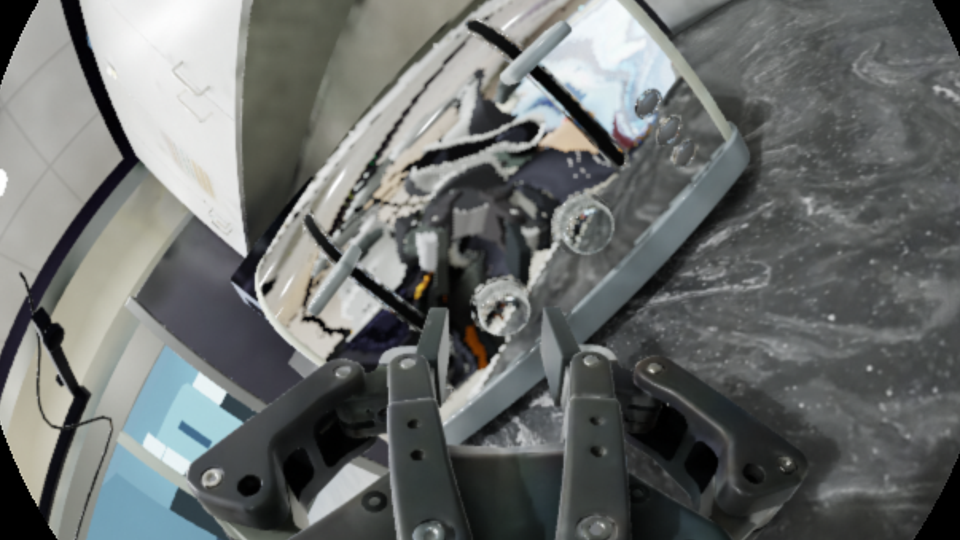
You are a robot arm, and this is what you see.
Input: Need depth of pixel (x=456, y=249) from the camera. Roughly is fine. Tell me briefly.
Output: Pixel (x=456, y=249) lies at roughly 0.16 m from the camera.
Input: would 0.015 m of forward travel leave the gripper short of pixel (x=570, y=134)
Output: yes
Input: Determine whether the gripper is lined up with pixel (x=456, y=249) to a tolerance of 0.02 m.
Output: no
